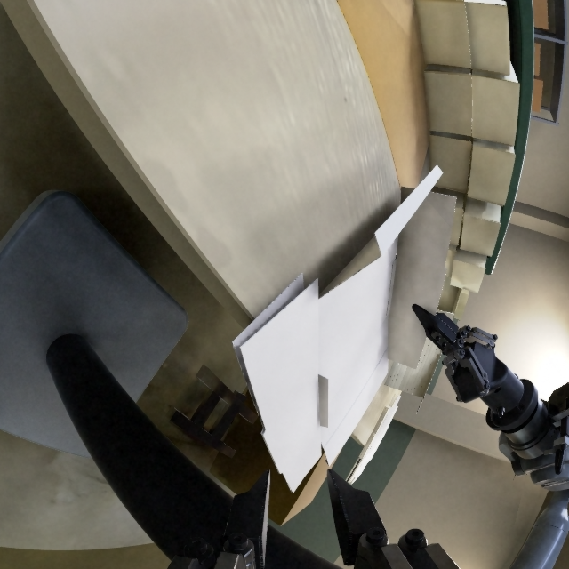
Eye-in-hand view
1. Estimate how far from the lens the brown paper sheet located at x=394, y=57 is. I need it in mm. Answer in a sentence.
In this image, the depth of the brown paper sheet located at x=394, y=57 is roughly 161 mm.
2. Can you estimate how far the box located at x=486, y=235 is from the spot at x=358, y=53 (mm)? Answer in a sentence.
Going straight from the spot at x=358, y=53 to the box located at x=486, y=235 covers 320 mm.
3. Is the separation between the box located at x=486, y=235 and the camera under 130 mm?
no
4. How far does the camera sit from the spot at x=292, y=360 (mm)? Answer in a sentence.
The z-distance from the camera to the spot at x=292, y=360 is 138 mm.
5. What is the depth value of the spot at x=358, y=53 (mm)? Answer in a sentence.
Seen from the camera, the spot at x=358, y=53 lies at a depth of 123 mm.
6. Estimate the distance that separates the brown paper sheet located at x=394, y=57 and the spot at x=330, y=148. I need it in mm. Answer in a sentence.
Measured in 3D, the distance from the brown paper sheet located at x=394, y=57 to the spot at x=330, y=148 is 127 mm.
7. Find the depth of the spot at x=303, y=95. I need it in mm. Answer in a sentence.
The estimated depth of the spot at x=303, y=95 from the camera is 100 mm.
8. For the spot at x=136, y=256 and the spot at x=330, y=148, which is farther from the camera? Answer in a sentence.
Comparing the spot at x=330, y=148 and the spot at x=136, y=256, the more distant object is the spot at x=136, y=256.
